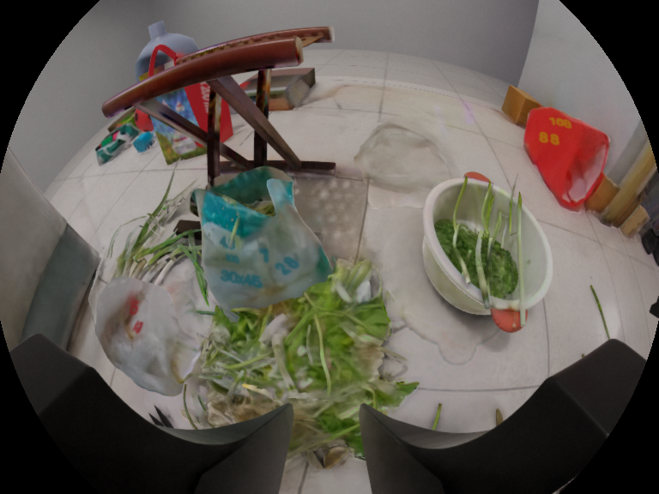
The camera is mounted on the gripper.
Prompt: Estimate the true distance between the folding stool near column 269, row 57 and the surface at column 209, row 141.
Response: Approximately 25.6 cm.

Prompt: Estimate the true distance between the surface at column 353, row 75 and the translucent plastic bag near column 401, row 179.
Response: Approximately 100.5 cm.

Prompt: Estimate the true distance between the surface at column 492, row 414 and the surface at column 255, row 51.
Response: Approximately 54.7 cm.

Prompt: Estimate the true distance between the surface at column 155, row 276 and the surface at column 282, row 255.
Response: Approximately 33.4 cm.

